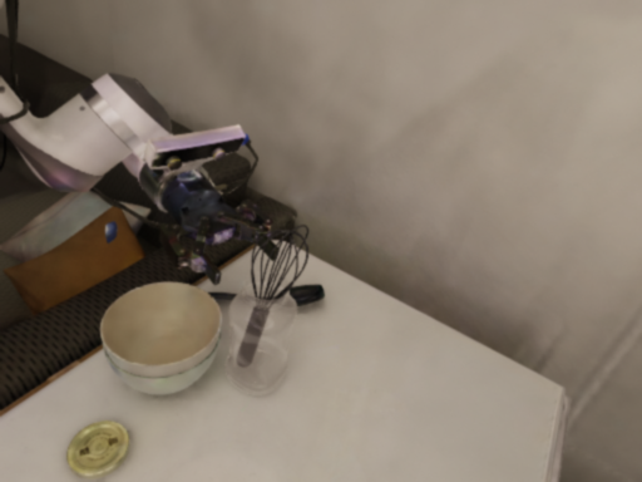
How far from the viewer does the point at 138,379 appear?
1.685 ft

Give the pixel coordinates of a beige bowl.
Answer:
[158, 324]

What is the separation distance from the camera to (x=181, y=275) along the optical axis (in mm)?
856

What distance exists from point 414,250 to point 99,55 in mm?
1129

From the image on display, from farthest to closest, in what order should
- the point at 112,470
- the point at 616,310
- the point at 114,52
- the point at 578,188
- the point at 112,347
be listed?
the point at 114,52 → the point at 616,310 → the point at 578,188 → the point at 112,347 → the point at 112,470

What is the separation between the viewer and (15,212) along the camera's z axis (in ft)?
3.940

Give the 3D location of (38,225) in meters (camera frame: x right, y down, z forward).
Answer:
(-0.709, -0.039, 1.077)

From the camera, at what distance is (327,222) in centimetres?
109.9

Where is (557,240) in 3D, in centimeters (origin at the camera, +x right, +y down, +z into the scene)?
(44.5, -0.1, 80.9)

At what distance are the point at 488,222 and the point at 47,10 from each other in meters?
1.493

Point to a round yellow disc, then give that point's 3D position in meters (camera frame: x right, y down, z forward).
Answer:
[95,461], at (-0.256, 0.250, 0.488)

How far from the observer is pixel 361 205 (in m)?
1.019

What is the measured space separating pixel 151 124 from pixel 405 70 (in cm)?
49.7

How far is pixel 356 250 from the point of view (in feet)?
3.559

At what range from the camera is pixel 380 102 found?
88.6cm

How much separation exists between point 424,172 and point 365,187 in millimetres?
149

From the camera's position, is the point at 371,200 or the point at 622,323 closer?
the point at 622,323

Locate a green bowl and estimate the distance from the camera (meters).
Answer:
(186,377), 0.533 meters

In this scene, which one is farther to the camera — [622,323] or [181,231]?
[622,323]

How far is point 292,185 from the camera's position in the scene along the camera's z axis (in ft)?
3.642
